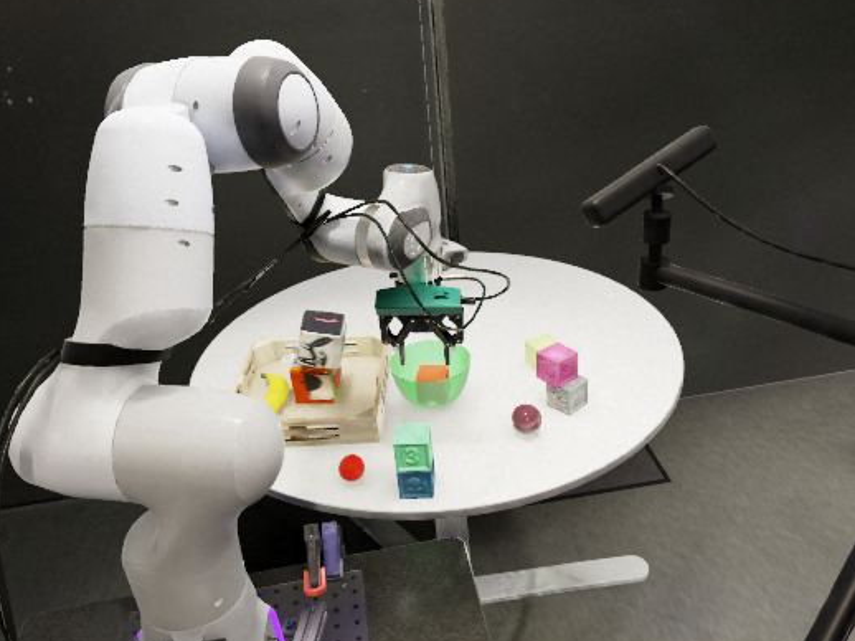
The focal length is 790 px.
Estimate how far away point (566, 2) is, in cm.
198.7
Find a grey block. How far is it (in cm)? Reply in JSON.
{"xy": [568, 403], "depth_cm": 140.4}
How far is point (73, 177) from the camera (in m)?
1.985
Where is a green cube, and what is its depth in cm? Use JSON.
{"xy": [416, 435], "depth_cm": 121.4}
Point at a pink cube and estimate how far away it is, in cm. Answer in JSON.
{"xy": [557, 356], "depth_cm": 139.2}
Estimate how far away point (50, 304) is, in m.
2.139
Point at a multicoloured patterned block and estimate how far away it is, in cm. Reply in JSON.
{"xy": [304, 392], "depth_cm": 146.8}
